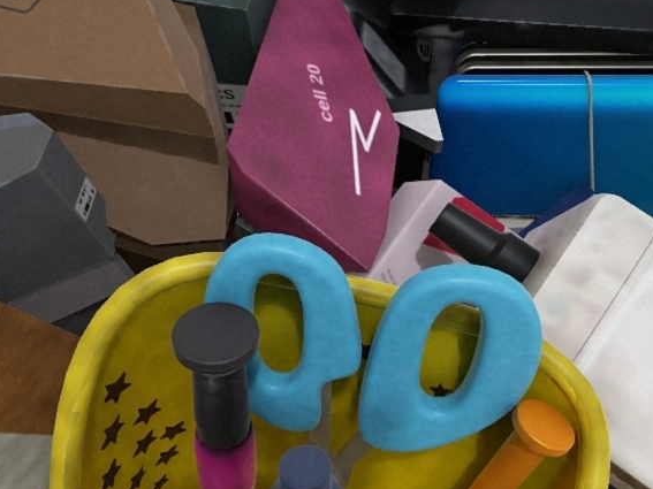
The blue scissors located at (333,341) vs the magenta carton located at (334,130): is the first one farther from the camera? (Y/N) N.
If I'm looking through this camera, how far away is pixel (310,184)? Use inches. 7.7
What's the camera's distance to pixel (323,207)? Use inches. 7.5
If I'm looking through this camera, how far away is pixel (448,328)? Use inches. 4.6
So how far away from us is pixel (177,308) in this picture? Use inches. 4.6
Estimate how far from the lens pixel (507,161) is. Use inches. 10.3
